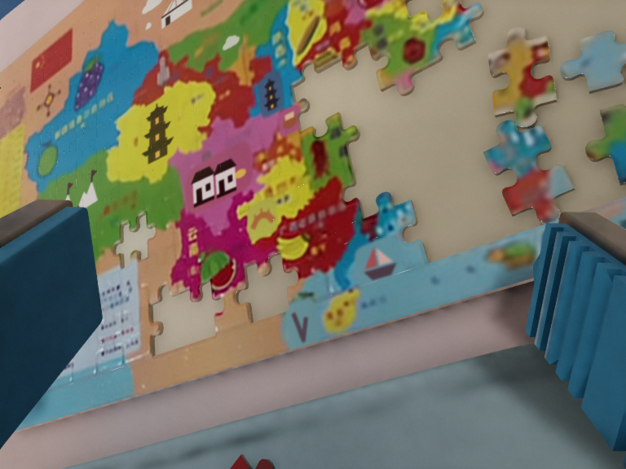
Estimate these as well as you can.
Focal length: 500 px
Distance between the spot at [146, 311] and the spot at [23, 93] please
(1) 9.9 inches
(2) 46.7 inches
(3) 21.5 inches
(1) 9.9 inches
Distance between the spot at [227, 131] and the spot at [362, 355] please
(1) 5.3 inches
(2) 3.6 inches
(1) 5.3 inches
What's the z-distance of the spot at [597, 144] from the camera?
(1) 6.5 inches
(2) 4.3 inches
(1) 6.5 inches
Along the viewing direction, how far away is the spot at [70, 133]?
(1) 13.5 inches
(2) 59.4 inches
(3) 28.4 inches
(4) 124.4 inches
(1) 13.5 inches
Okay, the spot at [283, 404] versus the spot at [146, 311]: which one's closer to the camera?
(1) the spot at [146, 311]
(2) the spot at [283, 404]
(2) the spot at [283, 404]
